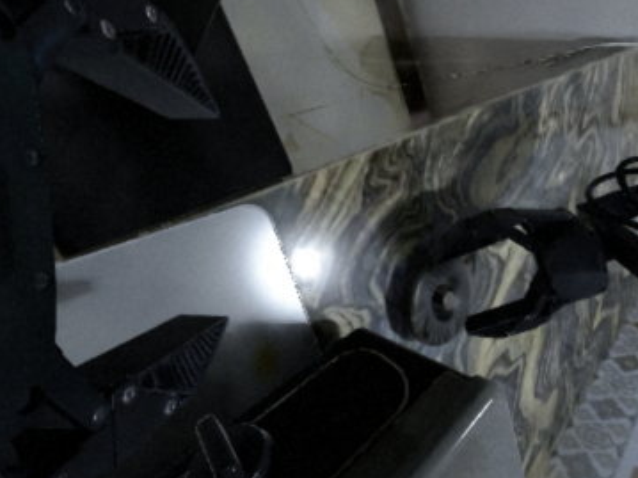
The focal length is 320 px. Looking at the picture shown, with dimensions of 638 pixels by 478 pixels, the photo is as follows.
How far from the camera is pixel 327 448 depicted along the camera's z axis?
170 millimetres

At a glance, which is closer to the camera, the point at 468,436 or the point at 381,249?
the point at 468,436

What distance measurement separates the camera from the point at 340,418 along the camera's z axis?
0.183m

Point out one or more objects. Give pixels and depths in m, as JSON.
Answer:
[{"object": "burner cap", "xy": [452, 318], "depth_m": 0.349}]

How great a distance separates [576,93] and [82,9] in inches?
28.68

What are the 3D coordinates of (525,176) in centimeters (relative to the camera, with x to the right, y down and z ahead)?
(32.7, -9.8, 46.1)

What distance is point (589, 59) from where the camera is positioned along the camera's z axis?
84.2 centimetres

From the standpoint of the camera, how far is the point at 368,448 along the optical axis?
167mm

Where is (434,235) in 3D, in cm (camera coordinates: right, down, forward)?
(14.2, -0.4, 36.9)

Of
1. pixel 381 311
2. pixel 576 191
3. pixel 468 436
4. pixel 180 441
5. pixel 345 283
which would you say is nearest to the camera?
pixel 468 436

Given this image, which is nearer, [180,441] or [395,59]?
[180,441]

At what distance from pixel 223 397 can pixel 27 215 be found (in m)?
0.228

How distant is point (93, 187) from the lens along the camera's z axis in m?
0.772

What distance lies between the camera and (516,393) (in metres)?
0.483

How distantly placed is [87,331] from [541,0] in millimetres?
1302

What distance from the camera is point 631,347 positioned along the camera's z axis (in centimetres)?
66.4

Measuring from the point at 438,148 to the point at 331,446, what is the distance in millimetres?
321

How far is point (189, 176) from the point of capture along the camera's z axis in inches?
33.62
